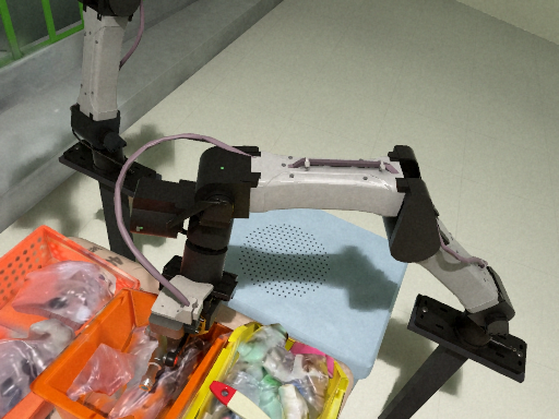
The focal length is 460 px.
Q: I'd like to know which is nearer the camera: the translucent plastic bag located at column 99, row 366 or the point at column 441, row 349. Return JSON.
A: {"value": "translucent plastic bag located at column 99, row 366"}
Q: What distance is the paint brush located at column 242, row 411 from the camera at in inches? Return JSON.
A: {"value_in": 21.0}
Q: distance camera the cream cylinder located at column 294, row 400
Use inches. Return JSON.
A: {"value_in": 22.0}
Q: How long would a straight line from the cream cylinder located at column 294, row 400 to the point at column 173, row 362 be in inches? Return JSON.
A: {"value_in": 6.6}
